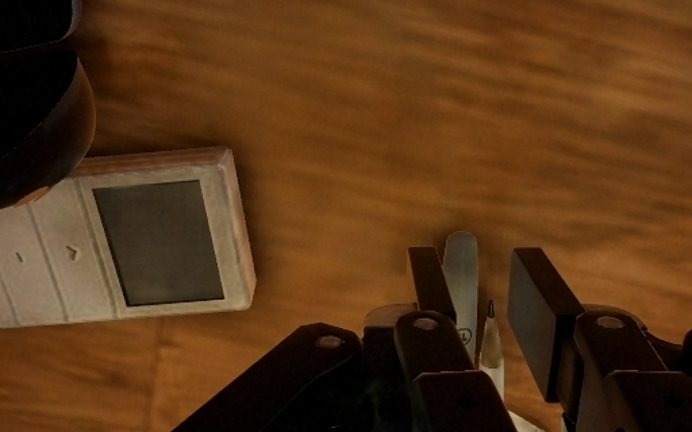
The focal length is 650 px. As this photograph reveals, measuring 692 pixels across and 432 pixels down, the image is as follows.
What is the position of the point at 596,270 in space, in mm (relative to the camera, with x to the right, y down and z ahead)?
(73, 16, 189)

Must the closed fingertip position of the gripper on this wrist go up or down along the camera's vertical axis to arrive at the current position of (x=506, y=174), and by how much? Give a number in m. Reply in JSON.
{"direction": "up", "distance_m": 0.028}

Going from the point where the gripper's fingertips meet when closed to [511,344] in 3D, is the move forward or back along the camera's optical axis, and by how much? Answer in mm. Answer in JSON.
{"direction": "forward", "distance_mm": 32}

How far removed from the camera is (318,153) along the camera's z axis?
0.569 feet

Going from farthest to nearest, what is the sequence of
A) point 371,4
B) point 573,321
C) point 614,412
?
point 371,4 > point 573,321 > point 614,412

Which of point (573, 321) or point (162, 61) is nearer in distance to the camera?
point (573, 321)

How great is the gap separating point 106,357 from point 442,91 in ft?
0.429

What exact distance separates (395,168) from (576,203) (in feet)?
0.168

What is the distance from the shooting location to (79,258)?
6.69 inches

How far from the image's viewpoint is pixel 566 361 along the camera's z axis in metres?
0.130

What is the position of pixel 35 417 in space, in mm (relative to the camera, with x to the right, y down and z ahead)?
(-102, 67, 215)

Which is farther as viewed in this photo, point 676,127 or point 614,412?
point 676,127

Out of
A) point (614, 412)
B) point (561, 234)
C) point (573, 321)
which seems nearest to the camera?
point (614, 412)

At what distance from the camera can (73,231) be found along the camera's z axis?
0.166 m

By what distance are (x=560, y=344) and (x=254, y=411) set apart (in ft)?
0.219

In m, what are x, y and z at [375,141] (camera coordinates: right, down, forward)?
(0.008, -0.020, 0.172)

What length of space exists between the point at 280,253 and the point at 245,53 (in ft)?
0.188

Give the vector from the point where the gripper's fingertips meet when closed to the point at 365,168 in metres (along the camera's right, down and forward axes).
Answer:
(-0.028, -0.030, 0.006)

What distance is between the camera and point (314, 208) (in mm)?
181

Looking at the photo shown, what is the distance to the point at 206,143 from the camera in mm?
172

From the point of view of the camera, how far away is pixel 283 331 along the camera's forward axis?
19.9 centimetres

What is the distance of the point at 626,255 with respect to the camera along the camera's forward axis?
0.187 meters

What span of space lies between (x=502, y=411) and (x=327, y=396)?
0.115ft

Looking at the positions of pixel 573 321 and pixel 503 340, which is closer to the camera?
pixel 573 321

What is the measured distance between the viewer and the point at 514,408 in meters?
0.213

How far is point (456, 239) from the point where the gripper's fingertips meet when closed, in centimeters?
1.3

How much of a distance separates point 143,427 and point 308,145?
115 millimetres
